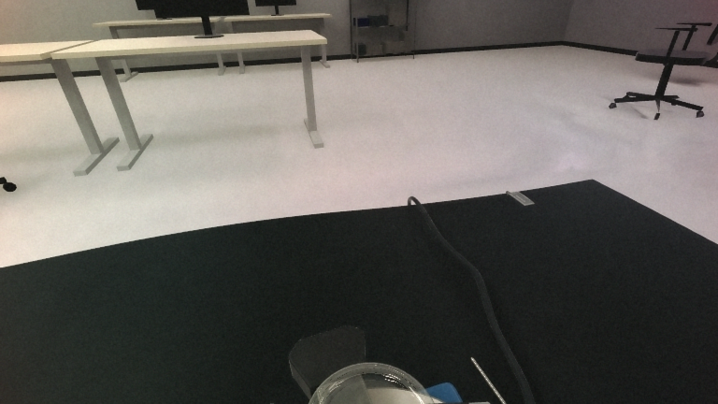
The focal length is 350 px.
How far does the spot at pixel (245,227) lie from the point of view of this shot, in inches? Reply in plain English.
It's about 20.1 in away.
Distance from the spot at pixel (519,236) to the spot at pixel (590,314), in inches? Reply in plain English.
I'd say 5.4 in.
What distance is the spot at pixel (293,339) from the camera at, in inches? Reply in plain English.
Maybe 13.4 in.
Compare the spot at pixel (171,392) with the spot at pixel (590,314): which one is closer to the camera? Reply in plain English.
That's the spot at pixel (171,392).
